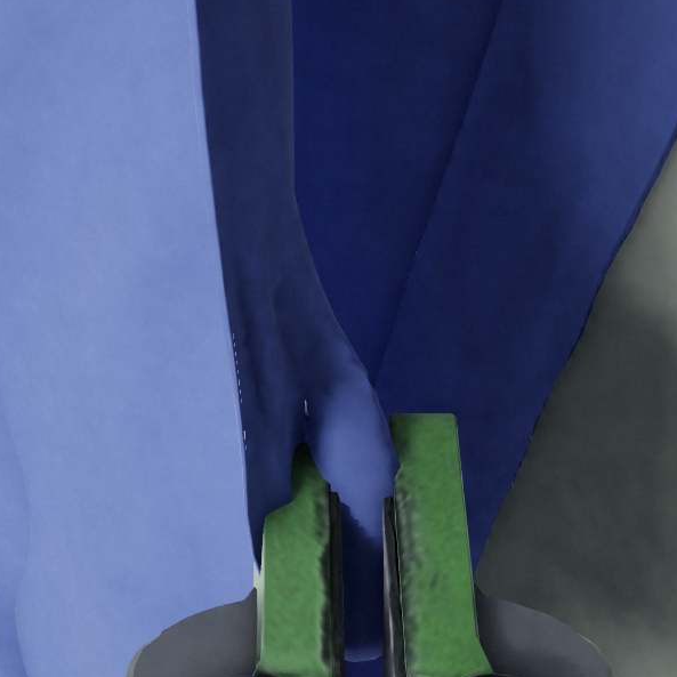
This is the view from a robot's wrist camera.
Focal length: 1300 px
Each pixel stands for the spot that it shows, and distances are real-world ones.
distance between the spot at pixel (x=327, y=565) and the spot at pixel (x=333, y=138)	14.9cm
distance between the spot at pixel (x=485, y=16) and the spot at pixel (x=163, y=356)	10.3cm
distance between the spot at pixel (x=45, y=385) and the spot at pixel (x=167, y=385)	4.9cm
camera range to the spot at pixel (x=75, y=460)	33.0cm
